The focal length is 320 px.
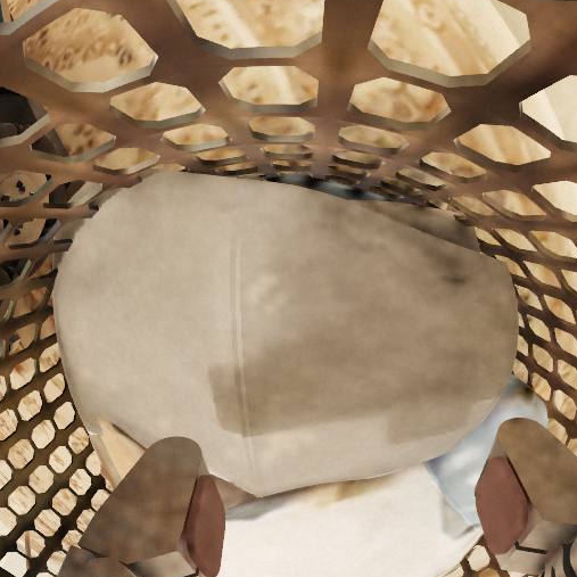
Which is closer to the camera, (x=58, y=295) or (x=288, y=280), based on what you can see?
(x=288, y=280)

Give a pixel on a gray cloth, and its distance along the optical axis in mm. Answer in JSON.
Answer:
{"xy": [159, 279], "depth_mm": 129}

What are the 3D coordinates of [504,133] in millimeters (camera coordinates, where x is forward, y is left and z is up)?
(231, -210, 152)

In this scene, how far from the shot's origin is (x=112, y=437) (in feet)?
0.565

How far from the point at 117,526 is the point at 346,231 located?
0.125m

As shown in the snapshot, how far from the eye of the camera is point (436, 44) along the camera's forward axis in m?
0.212

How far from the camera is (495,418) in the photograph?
0.154 meters

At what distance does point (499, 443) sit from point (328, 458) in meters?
0.095

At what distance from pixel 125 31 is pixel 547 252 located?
0.408 meters

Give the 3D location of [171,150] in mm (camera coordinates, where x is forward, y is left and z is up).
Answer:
(94, 40, 45)

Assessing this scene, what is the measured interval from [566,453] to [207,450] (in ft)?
0.558

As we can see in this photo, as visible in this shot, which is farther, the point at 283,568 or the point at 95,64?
the point at 95,64

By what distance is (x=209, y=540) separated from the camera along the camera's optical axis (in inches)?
2.85

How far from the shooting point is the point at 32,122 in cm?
24.0

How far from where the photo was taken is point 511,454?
72 millimetres

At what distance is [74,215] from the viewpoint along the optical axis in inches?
4.42

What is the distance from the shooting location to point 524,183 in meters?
0.066

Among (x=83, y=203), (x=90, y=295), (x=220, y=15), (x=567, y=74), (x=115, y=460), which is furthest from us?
(x=220, y=15)
